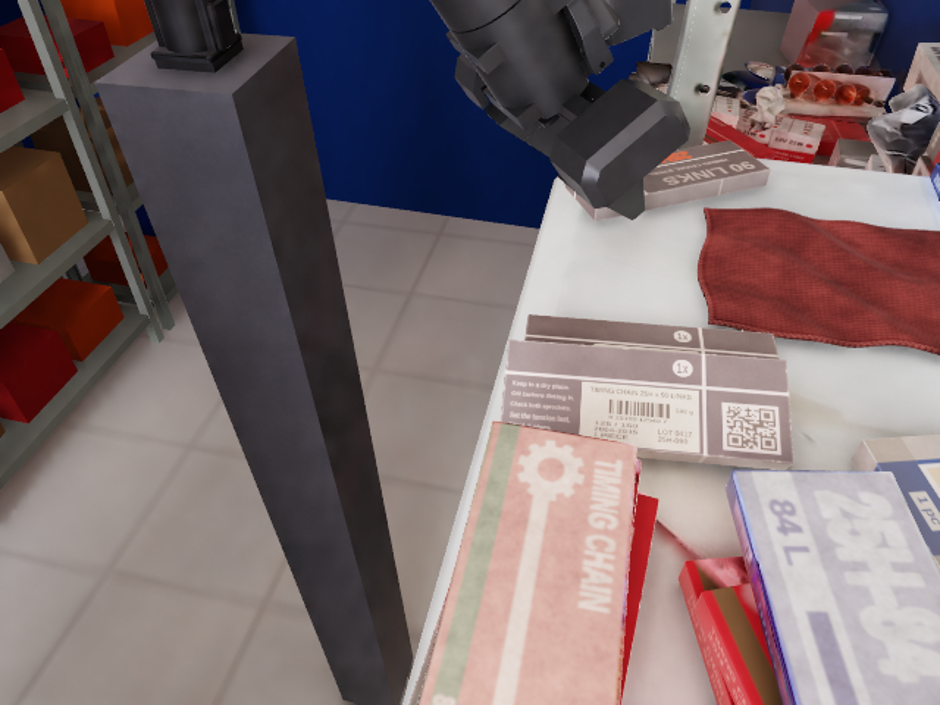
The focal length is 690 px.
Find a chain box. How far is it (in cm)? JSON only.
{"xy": [526, 594], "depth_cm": 22.1}
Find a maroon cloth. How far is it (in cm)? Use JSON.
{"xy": [743, 272], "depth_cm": 41.2}
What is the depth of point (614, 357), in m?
0.327
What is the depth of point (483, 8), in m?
0.338
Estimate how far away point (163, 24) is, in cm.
63.5
